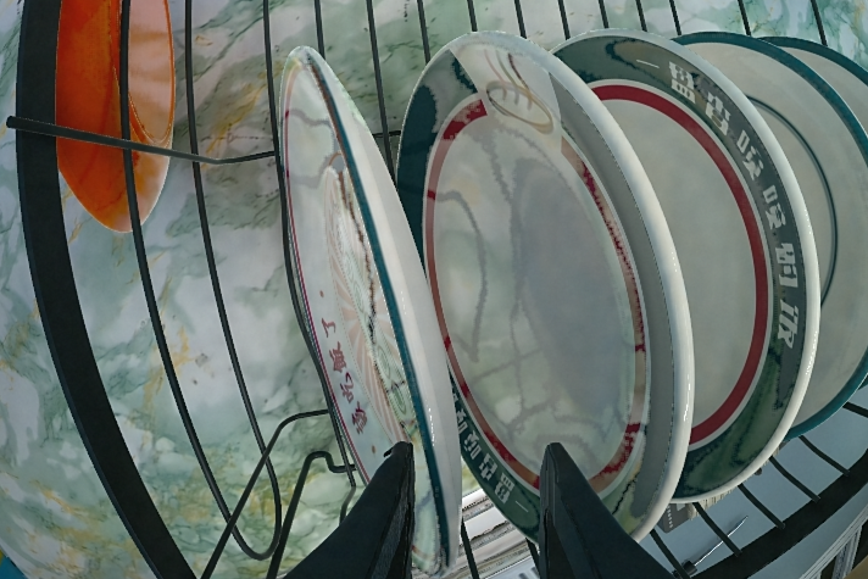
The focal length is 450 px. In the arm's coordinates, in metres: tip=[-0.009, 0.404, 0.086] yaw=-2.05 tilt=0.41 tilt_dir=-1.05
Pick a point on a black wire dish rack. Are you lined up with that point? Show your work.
Black wire dish rack: at (40, 65)
Where the gripper would land: (420, 329)
Gap right in the picture ≈ -0.108 m
Gap up in the picture ≈ 0.096 m
Picture right, in the arm's axes = (cos(yaw), sin(yaw)) = (cos(-2.05), sin(-2.05)) = (-0.461, -0.887)
Picture up, in the arm's axes = (-sin(yaw), cos(yaw)) = (0.887, -0.461)
Move = gap right × picture right + gap up × picture up = -0.108 × (-0.461, -0.887) + 0.096 × (0.887, -0.461) = (0.135, 0.052) m
Goal = tip + move = (-0.009, 0.404) + (0.135, 0.052) = (0.126, 0.456) m
Distance to move = √(0.135² + 0.052²) = 0.145 m
Lined up (within 0.02 m)? 0.145 ≥ 0.02, so no
